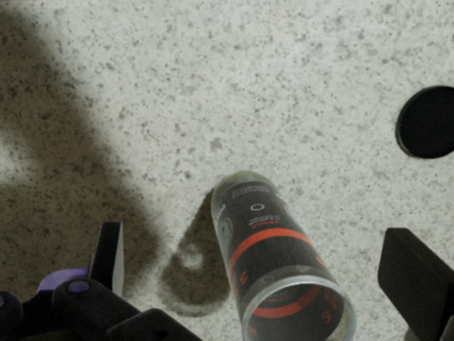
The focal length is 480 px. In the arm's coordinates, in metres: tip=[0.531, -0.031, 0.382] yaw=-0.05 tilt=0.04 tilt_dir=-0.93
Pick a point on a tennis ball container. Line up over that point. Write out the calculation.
Tennis ball container: pixel (273, 259)
Spot straight below the gripper: (185, 78)
Error right in the image ~ 0.053 m
Error up in the image ~ -0.091 m
Image right, in the arm's axes = (cos(yaw), sin(yaw)) = (cos(-0.05), sin(-0.05)) = (0.999, -0.050)
Image up, in the arm's axes = (-sin(yaw), cos(yaw)) = (0.050, 0.999)
Move = error right * image right + error up * image up = 0.053 * (0.999, -0.050) + (-0.091) * (0.050, 0.999) = (0.048, -0.094) m
Target = tip + move = (0.531, -0.031) + (0.048, -0.094) = (0.579, -0.125) m
Length of the move = sqrt(0.048**2 + (-0.094)**2) = 0.106 m
Already lined up (within 0.02 m)? 0.106 >= 0.02, so no
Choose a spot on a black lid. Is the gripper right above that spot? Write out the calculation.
Black lid: pixel (433, 115)
Spot straight below the gripper: (185, 78)
Error right in the image ~ 0.256 m
Error up in the image ~ -0.031 m
Image right, in the arm's axes = (cos(yaw), sin(yaw)) = (cos(-0.05), sin(-0.05)) = (0.999, -0.050)
Image up, in the arm's axes = (-sin(yaw), cos(yaw)) = (0.050, 0.999)
Move = error right * image right + error up * image up = 0.256 * (0.999, -0.050) + (-0.031) * (0.050, 0.999) = (0.254, -0.044) m
Target = tip + move = (0.531, -0.031) + (0.254, -0.044) = (0.785, -0.075) m
Length of the move = sqrt(0.254**2 + (-0.044)**2) = 0.258 m
Lined up (within 0.02 m)? 0.258 >= 0.02, so no
